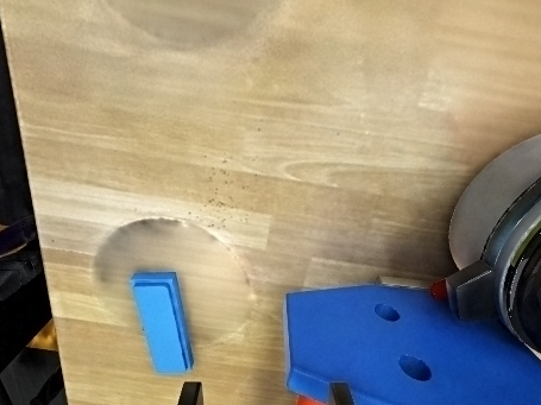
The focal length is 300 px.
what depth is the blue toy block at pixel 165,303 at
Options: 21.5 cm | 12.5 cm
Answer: 21.5 cm
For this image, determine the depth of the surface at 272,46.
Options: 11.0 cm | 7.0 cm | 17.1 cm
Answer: 17.1 cm
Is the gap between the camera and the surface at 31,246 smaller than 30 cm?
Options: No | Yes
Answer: No
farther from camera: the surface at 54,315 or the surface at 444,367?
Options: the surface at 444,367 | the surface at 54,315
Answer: the surface at 54,315
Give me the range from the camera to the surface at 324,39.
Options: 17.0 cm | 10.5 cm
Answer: 17.0 cm
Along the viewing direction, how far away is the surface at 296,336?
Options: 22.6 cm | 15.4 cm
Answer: 15.4 cm
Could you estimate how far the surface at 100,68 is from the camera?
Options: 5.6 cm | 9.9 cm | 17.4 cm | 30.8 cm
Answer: 17.4 cm
